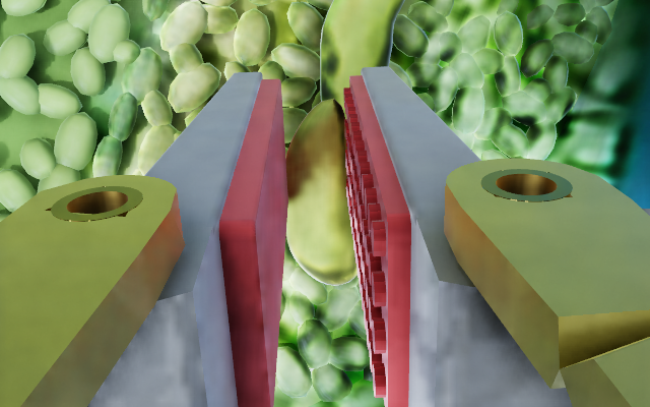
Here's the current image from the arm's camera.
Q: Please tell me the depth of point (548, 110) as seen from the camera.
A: That's 18.1 centimeters.
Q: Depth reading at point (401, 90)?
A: About 9.1 centimeters from the camera.
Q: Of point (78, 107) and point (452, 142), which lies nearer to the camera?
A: Point (452, 142) is in front.
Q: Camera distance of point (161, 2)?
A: 16.1 centimeters.
